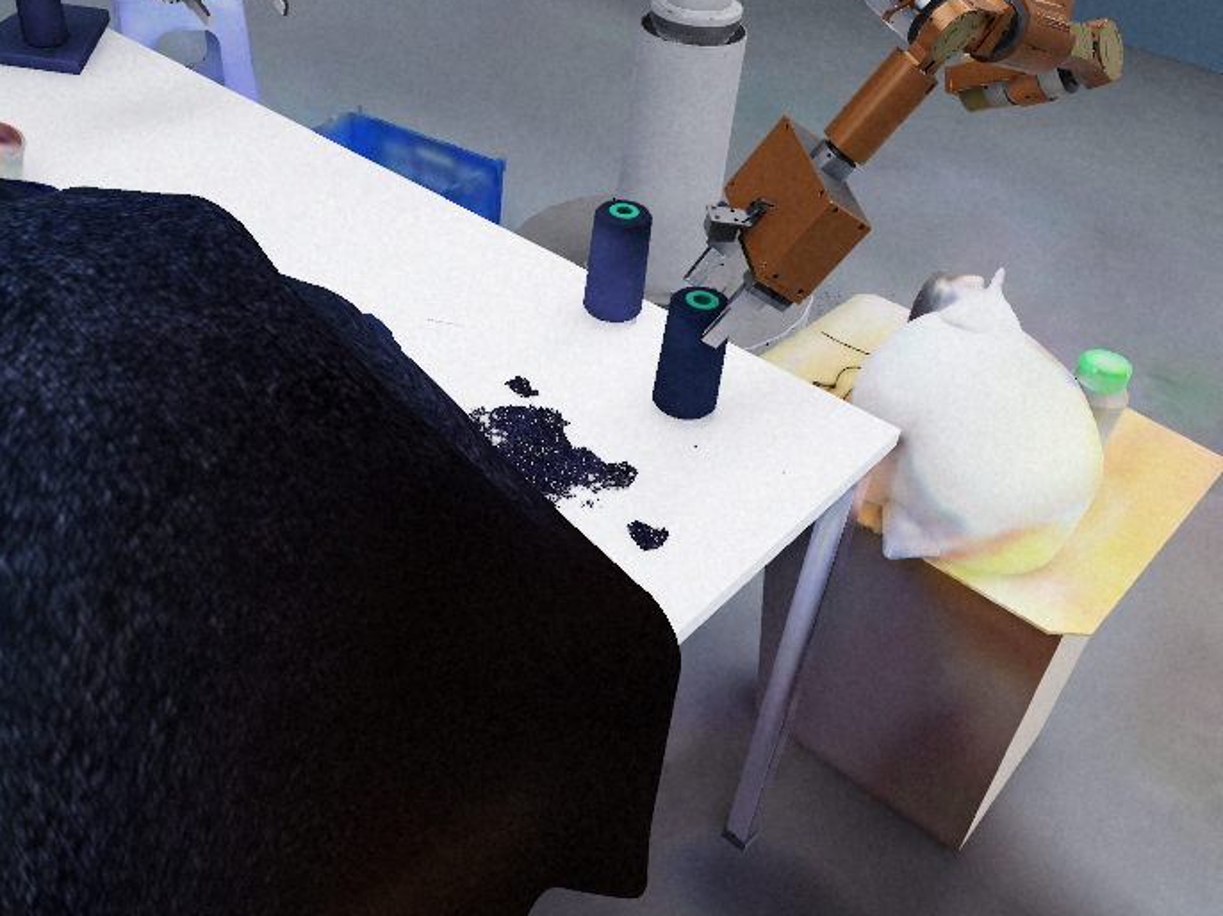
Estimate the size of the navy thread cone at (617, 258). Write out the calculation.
True size ≈ 12.3 cm
Edge pixels: (610, 322), (625, 199)
Size in the image = sqrt((625 - 610)^2 + (322 - 199)^2) = 124 px
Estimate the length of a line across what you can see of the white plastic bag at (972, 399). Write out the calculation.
True size ≈ 31.6 cm
Edge pixels: (956, 274), (995, 575)
Size in the image = sqrt((995 - 956)^2 + (575 - 274)^2) = 304 px
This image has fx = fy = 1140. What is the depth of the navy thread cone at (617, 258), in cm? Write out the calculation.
Distance = focal length * true size / size in the image = 1140 * 12.3 / 124 = 113.1 cm
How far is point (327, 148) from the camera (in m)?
1.45
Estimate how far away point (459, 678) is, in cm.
69.0
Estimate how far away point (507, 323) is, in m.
1.16
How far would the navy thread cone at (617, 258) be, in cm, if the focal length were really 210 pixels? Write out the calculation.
Distance = focal length * true size / size in the image = 210 * 12.3 / 124 = 20.8 cm
